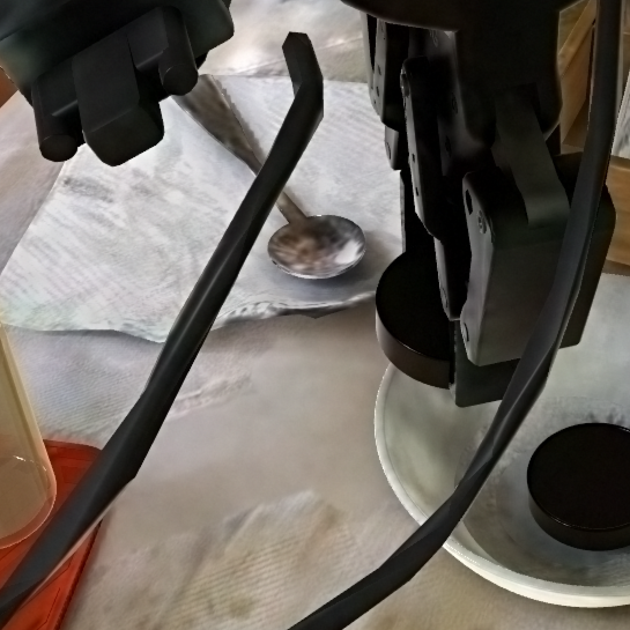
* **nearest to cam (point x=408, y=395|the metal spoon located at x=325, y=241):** point x=408, y=395
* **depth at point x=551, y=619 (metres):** 0.461
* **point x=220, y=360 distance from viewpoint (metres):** 0.558
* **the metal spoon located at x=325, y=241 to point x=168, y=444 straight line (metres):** 0.124
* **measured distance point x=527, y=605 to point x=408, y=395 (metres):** 0.084
